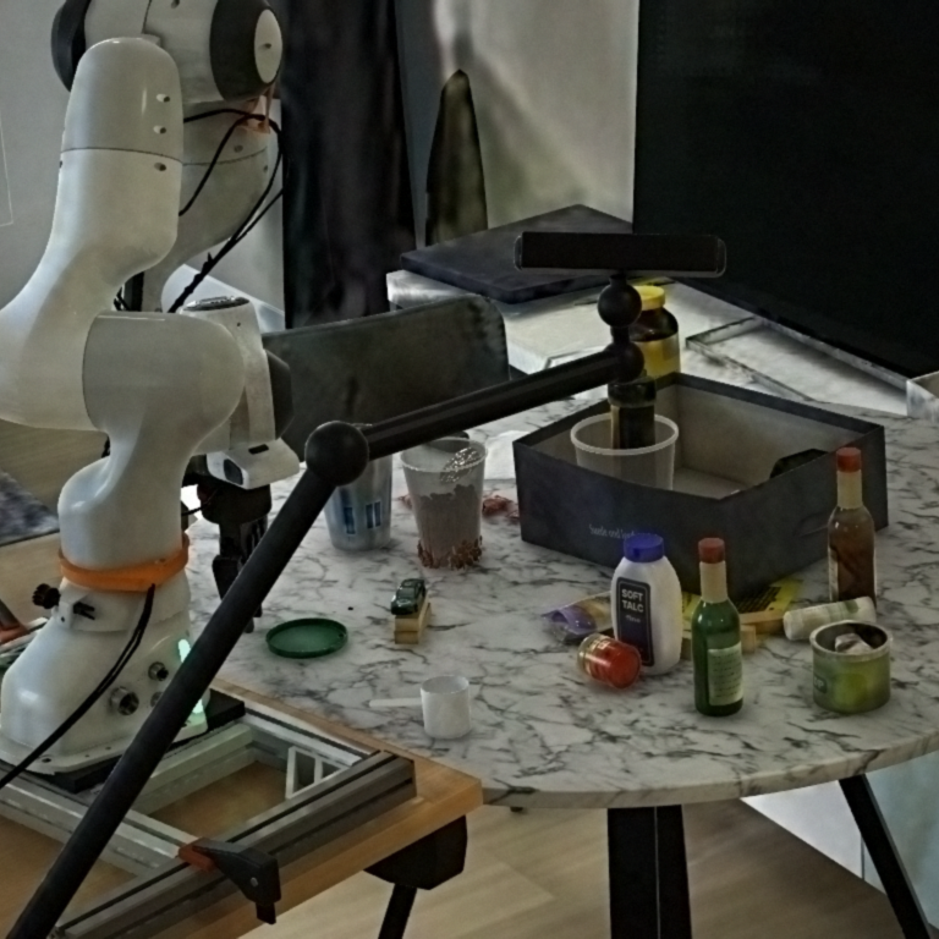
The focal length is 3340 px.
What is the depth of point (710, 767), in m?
3.163
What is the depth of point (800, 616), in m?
3.401
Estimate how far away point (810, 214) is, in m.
4.472
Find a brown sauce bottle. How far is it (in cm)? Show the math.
Location: (858, 567)
Edges: (827, 541), (875, 539)
Apparent span = √((875 − 827)² + (541 − 539)²) = 48 px
Real span ≈ 4.9 cm
Depth = focal length × real span ÷ apparent span = 3340 × 4.9 ÷ 48 = 341.0 cm
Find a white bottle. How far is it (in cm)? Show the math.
Location: (637, 585)
Edges: (611, 615), (682, 613)
Apparent span = √((682 − 611)² + (615 − 613)²) = 71 px
Real span ≈ 7.3 cm
Depth = focal length × real span ÷ apparent span = 3340 × 7.3 ÷ 71 = 343.4 cm
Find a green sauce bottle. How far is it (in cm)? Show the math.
Location: (707, 655)
Edges: (692, 640), (740, 638)
Apparent span = √((740 − 692)² + (640 − 638)²) = 48 px
Real span ≈ 4.7 cm
Depth = focal length × real span ÷ apparent span = 3340 × 4.7 ÷ 48 = 327.0 cm
